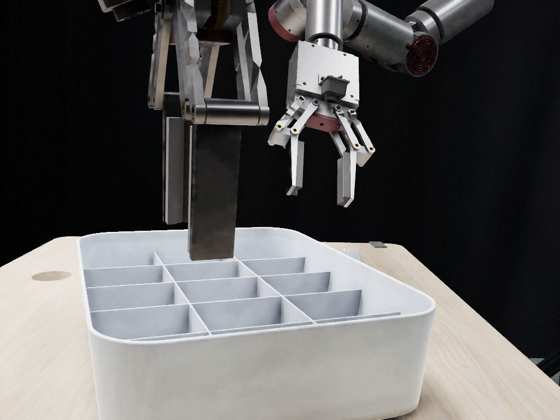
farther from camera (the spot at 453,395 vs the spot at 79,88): spot at 79,88
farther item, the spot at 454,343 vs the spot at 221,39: spot at 454,343
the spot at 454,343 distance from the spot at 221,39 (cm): 38.8
